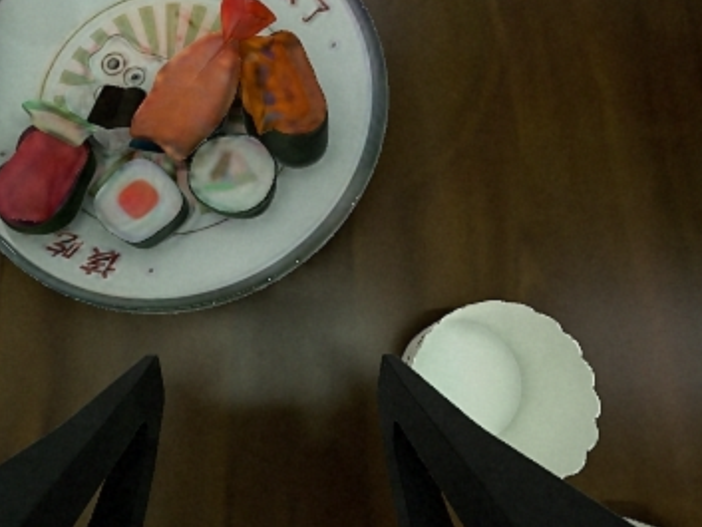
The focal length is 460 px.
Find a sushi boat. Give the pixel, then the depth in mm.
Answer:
[283,114], 170 mm

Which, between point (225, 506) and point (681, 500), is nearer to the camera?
point (225, 506)

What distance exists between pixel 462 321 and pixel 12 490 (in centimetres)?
17.6

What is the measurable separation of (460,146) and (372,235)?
0.194ft

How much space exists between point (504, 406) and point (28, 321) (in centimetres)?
20.7

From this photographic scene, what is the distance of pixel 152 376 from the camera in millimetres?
95

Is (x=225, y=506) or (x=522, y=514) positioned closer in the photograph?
(x=522, y=514)

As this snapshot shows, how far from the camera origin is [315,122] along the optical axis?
0.564 ft

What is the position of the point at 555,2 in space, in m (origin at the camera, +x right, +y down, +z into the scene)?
(0.096, -0.127, 0.243)

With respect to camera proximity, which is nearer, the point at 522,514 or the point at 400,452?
the point at 522,514

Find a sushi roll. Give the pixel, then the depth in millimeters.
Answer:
(245, 185), 181 millimeters

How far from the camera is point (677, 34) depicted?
0.812ft

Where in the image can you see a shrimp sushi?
(170, 106)

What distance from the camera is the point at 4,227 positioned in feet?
0.55

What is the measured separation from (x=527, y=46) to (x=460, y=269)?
0.11 m

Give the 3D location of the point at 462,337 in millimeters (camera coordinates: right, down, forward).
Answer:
(43, 30, 205)

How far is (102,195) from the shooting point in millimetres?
172

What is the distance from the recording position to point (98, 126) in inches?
6.98

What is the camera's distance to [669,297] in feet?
0.74

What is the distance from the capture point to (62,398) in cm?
18.3

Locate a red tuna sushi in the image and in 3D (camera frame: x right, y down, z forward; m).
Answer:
(48, 181), at (-0.120, -0.033, 0.163)
